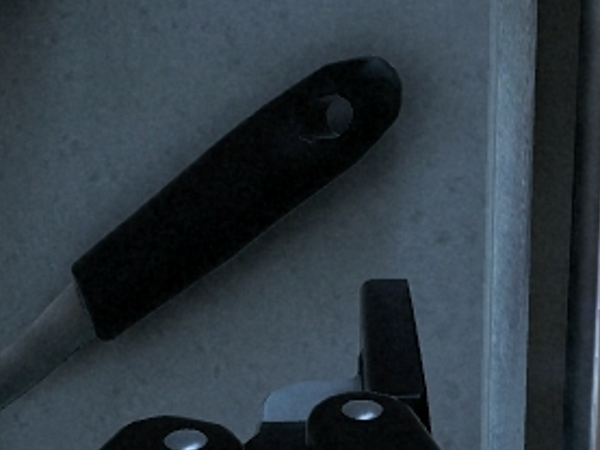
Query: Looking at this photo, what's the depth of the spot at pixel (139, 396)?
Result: roughly 13.6in
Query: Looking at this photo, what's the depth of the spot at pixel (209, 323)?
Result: roughly 13.0in
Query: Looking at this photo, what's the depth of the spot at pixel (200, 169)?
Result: roughly 11.9in
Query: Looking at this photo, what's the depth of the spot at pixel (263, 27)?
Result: roughly 12.3in
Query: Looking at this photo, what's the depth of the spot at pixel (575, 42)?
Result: roughly 17.7in
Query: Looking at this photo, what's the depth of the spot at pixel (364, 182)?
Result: roughly 12.0in
